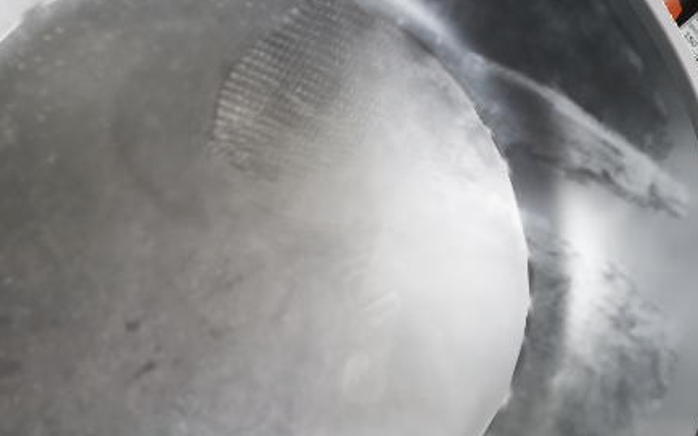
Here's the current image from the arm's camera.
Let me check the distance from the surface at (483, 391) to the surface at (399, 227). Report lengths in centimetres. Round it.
6 centimeters

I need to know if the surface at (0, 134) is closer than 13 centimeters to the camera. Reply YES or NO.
NO

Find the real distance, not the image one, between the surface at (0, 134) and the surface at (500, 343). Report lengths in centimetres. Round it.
17 centimeters

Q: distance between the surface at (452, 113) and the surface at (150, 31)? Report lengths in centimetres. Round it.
10 centimeters

